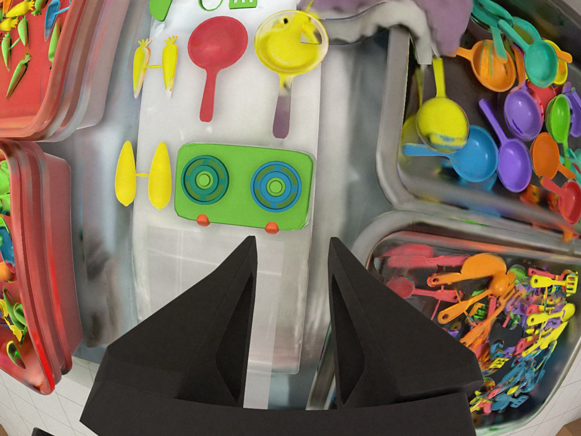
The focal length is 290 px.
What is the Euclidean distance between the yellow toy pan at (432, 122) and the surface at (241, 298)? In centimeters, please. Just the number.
16.1
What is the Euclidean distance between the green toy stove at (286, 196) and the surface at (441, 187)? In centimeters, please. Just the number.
10.4
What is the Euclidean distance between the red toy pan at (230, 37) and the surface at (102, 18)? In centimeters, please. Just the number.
9.2
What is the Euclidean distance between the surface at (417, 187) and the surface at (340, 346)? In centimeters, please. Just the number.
11.3
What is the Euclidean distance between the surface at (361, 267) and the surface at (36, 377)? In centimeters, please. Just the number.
28.7
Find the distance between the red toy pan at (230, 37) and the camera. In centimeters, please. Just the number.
16.7
